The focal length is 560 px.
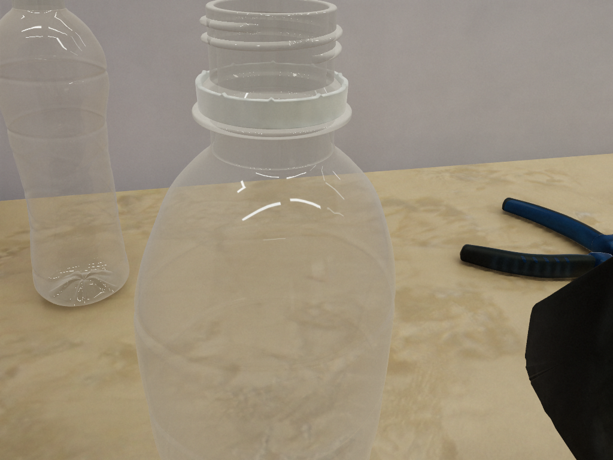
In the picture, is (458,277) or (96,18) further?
(96,18)

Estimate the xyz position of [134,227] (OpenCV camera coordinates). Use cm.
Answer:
(-14.1, -0.2, 46.0)

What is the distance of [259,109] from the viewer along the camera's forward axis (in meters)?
0.100

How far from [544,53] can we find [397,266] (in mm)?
336

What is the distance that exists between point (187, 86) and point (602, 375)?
490 millimetres

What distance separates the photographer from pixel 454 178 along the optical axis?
579 millimetres

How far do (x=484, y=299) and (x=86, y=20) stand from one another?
15.27 inches

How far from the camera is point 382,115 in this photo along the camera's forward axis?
1.907ft

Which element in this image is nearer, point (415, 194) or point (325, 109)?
point (325, 109)

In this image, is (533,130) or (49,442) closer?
(49,442)

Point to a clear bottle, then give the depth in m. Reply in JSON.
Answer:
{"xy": [54, 94], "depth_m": 0.293}

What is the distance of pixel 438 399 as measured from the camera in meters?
0.303

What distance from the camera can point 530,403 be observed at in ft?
0.992

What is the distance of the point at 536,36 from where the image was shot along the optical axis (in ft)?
1.927

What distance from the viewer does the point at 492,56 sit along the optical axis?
58.4cm

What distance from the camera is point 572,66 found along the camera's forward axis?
617 millimetres

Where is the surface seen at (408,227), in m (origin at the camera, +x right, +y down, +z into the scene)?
(0.087, -0.002, 0.479)

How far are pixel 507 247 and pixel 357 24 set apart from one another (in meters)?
0.250
